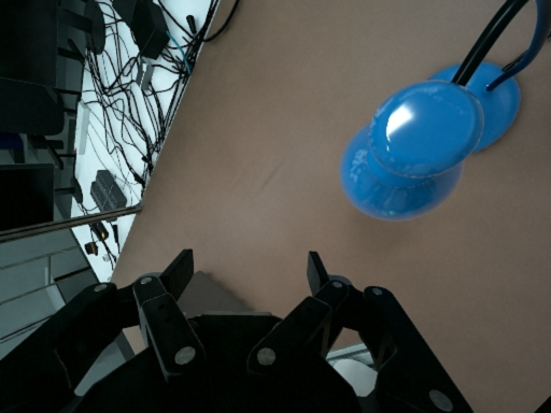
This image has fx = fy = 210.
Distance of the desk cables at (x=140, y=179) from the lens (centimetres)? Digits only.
96.7
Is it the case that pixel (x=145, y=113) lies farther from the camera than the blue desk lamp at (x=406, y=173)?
yes
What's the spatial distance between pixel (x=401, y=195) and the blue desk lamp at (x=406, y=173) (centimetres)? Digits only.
6.6
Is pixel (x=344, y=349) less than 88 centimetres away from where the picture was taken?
yes
